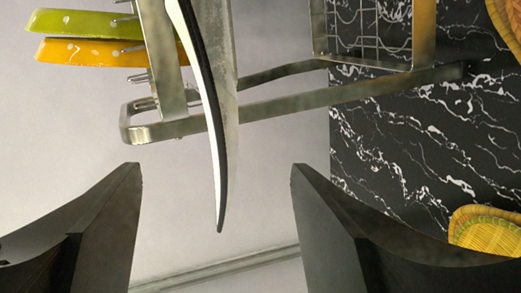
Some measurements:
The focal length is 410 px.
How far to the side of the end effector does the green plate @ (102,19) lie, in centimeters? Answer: Left by 12.1 cm
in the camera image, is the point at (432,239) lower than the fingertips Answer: Yes
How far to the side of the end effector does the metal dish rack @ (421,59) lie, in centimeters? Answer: Right by 23.0 cm
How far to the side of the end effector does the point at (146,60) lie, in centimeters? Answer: Left by 8.1 cm
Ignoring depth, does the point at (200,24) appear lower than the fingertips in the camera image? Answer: No
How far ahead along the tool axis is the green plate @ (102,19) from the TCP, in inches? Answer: 11.3 in
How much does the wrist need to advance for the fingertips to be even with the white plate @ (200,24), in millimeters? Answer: 20 mm
